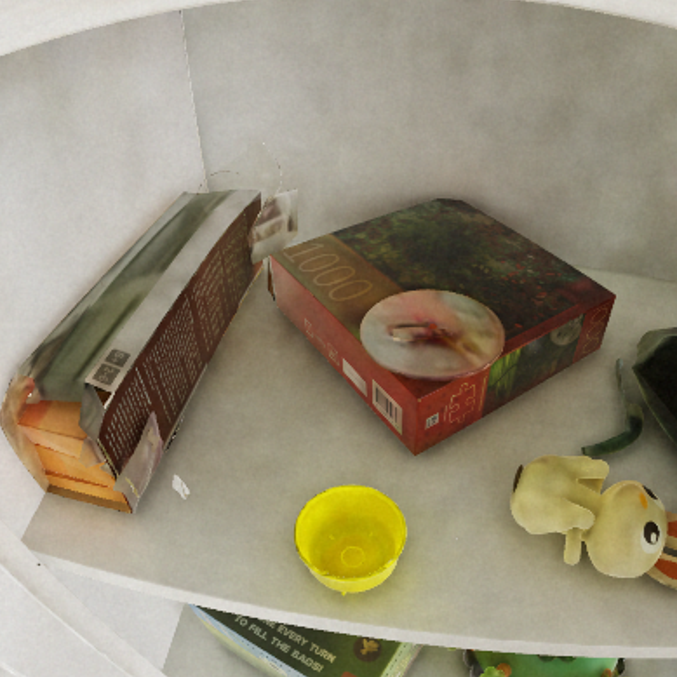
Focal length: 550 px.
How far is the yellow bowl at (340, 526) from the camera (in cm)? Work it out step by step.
Actual span ≈ 6.0 cm
Edges: (313, 497), (389, 574)
Apparent span = √((389 − 313)² + (574 − 497)²) = 108 px
Distance from the camera = focal length × actual span ÷ apparent span = 550 × 6.0 ÷ 108 = 30.6 cm
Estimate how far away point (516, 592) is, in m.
0.298
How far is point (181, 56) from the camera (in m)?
0.411
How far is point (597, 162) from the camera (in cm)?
45.5
